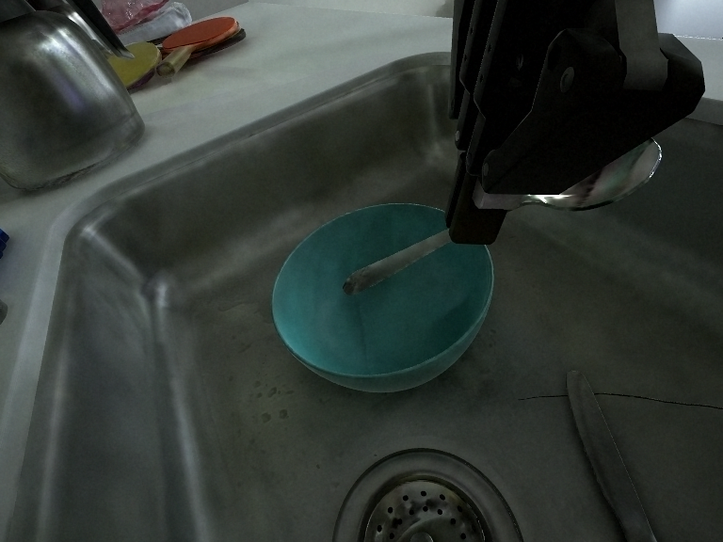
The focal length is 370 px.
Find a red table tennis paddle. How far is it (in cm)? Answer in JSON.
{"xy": [209, 31], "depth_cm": 71.7}
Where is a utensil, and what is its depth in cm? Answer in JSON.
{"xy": [632, 516], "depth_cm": 20.9}
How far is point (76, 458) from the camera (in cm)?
18.6
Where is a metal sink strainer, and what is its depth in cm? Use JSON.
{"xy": [429, 524], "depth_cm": 25.9}
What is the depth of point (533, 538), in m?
0.218
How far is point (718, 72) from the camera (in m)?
0.254
